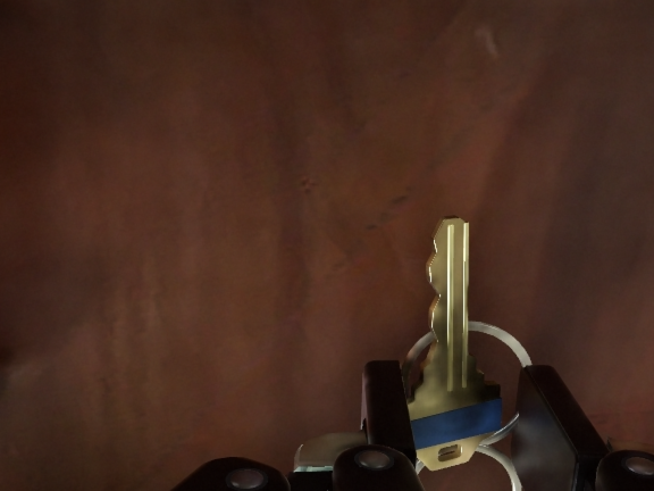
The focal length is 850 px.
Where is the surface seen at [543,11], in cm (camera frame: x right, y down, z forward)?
(4.4, -4.7, 17.4)

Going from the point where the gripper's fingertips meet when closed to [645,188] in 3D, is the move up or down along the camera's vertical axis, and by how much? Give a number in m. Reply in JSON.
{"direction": "up", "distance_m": 0.044}

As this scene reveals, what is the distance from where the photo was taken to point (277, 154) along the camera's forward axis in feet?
0.595

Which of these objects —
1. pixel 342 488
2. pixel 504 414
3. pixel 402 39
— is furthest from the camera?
pixel 504 414

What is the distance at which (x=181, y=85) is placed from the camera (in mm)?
177

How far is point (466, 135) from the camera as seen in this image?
0.593 feet

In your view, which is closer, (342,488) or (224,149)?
(342,488)

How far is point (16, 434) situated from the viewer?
0.656 ft

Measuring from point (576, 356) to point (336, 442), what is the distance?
8.0 centimetres

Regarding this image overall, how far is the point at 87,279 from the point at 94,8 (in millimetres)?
58

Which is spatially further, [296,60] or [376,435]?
[296,60]

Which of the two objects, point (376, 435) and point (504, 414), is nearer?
point (376, 435)

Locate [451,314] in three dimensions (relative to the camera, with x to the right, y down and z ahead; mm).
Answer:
(23, 13, 156)

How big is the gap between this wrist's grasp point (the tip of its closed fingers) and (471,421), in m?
0.006

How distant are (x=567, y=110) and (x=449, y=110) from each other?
0.025 metres

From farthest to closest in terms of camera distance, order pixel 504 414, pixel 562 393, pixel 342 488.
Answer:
pixel 504 414, pixel 562 393, pixel 342 488

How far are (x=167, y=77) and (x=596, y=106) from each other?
9.0 cm

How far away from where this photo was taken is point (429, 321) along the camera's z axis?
0.514 feet

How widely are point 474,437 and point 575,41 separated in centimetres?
8.3

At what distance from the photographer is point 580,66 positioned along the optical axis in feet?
0.580

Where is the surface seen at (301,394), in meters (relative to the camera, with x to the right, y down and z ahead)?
(-0.006, 0.035, 0.198)

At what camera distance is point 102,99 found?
0.178 metres

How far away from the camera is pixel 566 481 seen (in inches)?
5.40

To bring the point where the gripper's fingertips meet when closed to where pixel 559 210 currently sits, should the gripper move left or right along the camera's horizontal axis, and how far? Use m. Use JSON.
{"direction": "right", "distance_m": 0.025}

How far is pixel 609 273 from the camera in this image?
0.624 feet

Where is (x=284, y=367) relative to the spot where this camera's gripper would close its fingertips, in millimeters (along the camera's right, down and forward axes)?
(-35, -4, 25)
